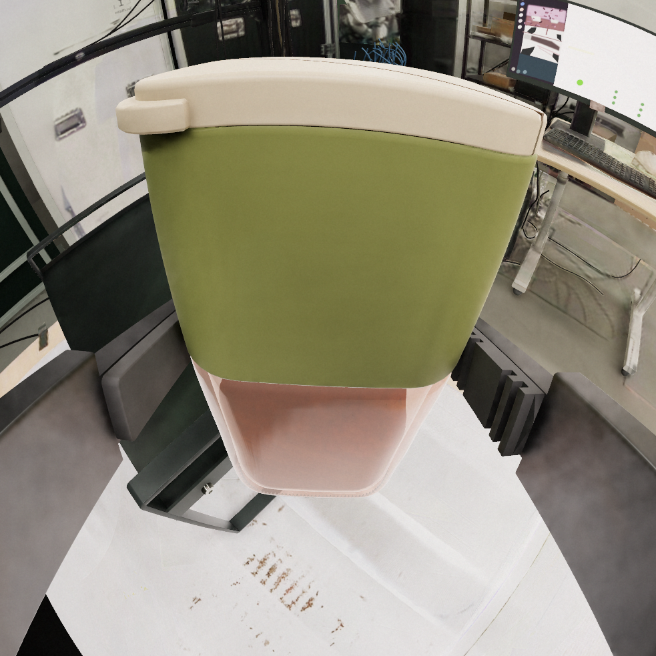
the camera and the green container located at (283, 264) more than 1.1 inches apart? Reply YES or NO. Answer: YES
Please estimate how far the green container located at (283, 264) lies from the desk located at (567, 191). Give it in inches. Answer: Best guess: 62.7 inches.
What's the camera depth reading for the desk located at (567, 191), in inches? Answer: Depth: 45.3 inches.
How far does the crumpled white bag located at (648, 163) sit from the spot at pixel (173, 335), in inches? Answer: approx 58.0 inches
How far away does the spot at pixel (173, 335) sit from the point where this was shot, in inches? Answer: About 2.5 inches from the camera.
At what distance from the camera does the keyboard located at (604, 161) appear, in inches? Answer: That's 30.6 inches.
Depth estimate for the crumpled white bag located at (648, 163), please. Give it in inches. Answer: Looks like 30.3 inches.
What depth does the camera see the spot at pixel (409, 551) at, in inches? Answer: Roughly 10.5 inches.
